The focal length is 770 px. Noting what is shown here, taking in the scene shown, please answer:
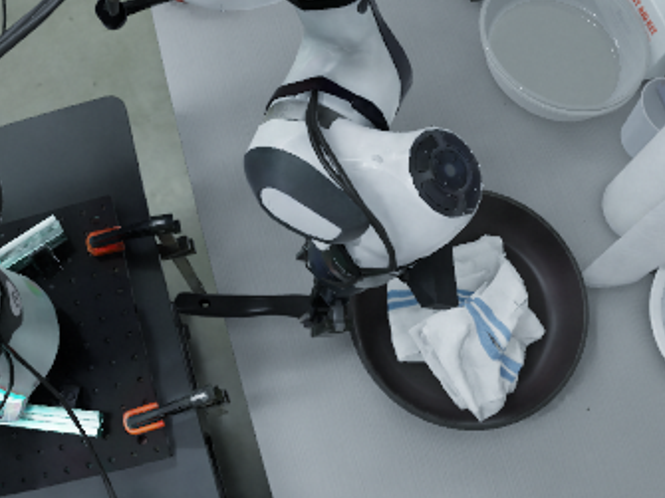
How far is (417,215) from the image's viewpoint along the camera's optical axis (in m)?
0.552

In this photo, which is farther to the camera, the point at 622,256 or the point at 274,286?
the point at 274,286

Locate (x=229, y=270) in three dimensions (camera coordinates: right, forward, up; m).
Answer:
(-0.135, 0.994, -0.028)

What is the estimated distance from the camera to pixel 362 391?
37.57 inches

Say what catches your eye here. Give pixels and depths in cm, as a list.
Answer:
- large clear plastic container (538, 58): 110.6 cm
- white paper towel roll (652, 201): 92.5 cm
- white blue striped towel (463, 340): 89.4 cm

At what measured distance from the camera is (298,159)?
0.554 meters

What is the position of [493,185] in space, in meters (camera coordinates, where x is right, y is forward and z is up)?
(0.225, 1.054, 0.089)

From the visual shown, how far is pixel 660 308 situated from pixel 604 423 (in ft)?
0.588

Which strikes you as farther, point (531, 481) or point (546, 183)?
point (546, 183)

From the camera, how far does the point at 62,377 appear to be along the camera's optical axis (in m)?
0.787

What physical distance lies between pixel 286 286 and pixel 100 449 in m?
0.335

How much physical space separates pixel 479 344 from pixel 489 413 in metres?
0.104

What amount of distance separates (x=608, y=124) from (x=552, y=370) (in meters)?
0.397

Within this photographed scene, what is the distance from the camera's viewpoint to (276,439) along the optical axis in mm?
929

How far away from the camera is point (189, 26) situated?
3.639ft

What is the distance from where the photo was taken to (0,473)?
2.462 feet

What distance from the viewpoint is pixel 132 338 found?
2.641 feet

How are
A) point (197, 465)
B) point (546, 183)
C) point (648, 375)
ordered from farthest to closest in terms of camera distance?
point (546, 183), point (648, 375), point (197, 465)
